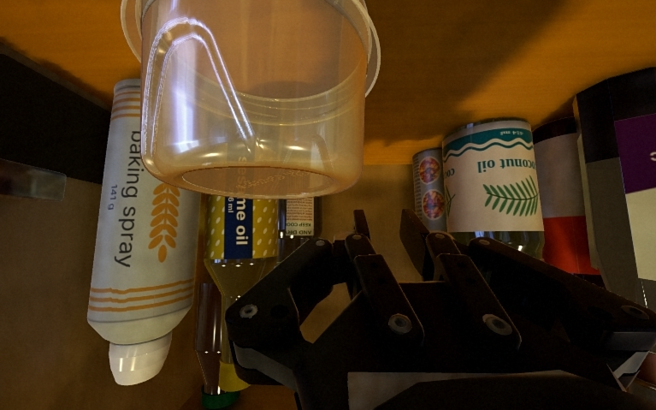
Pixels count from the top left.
1. How far does the white spray can at pixel (167,216) lie from the point of view of this shot? Roughly is fine. Reply in plain English.
The white spray can at pixel (167,216) sits about 16 centimeters away.
2. If I'm looking through this camera, how far away is pixel (552,103)? Roughly is fine. Reply in plain English.
It's roughly 19 centimeters from the lens.
3. How far is pixel (626,13) from me, looking through this camera? Roughly is fine. Reply in plain English.
It's about 11 centimeters away.
4. i need the depth for pixel (346,193)
Roughly is fine. Reply in plain English.
It's 35 centimeters away.
5. What distance separates pixel (192,298) from the camera? Roughly is fine. Reply in plain English.
Somewhere near 17 centimeters.
